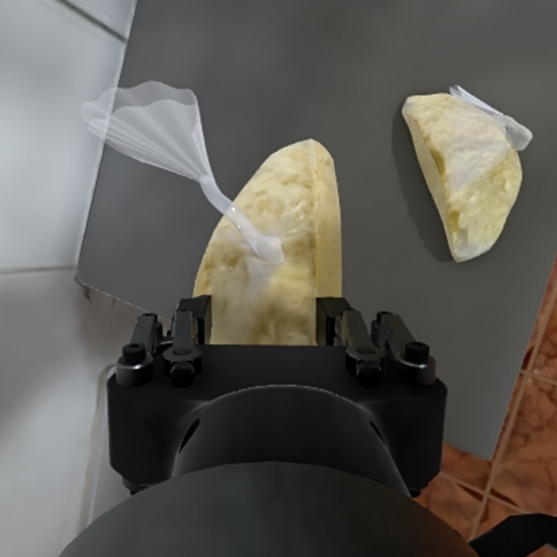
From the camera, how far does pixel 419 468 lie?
0.121m

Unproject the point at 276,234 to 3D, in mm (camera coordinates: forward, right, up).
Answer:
(205, -1, 21)

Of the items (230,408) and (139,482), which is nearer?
(230,408)

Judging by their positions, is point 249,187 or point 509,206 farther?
point 509,206

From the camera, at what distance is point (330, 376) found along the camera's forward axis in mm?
130

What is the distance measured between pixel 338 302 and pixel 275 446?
0.127 meters

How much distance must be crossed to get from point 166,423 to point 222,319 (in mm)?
106

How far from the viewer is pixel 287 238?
0.205m

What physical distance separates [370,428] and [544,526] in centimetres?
3.2

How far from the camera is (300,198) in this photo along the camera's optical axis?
210 mm

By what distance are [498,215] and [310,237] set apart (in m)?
0.240

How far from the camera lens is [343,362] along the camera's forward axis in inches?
5.48

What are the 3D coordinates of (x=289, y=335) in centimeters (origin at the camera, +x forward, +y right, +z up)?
(20.8, 0.4, -2.5)

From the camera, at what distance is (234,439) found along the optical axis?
0.083m

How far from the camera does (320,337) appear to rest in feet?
0.644

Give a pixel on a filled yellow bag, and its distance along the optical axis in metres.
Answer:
(258, 257), 0.206 metres

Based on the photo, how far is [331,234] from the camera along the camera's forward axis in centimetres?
21.4

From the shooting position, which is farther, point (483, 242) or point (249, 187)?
point (483, 242)
